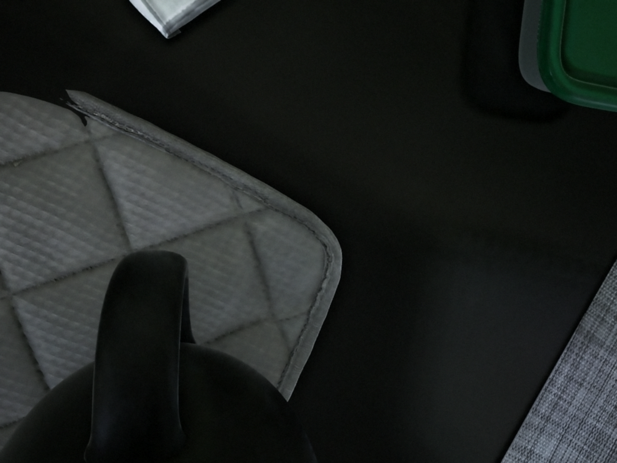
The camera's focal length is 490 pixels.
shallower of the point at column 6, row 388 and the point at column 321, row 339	the point at column 6, row 388
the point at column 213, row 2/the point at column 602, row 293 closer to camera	the point at column 213, row 2
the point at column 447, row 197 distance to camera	28 centimeters
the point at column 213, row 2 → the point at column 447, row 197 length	16 centimeters
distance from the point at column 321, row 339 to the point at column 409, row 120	13 centimeters
